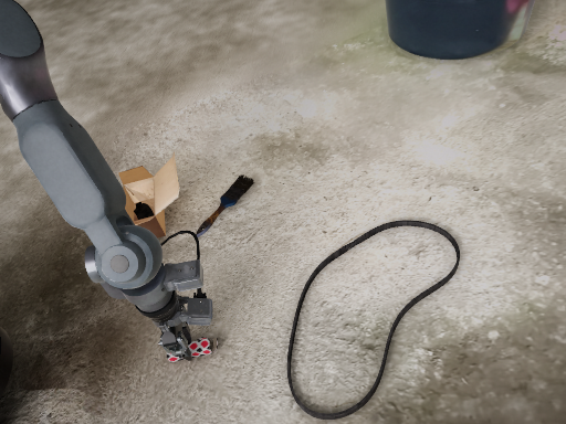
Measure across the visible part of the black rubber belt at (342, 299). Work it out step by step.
Actual size ≈ 20.7 cm
Opposite edges: (309, 277), (393, 333)
Apparent size = √((393 - 309)² + (333 - 277)²) = 101 px
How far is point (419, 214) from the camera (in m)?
1.091
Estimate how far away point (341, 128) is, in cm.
134.5
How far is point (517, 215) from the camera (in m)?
1.045
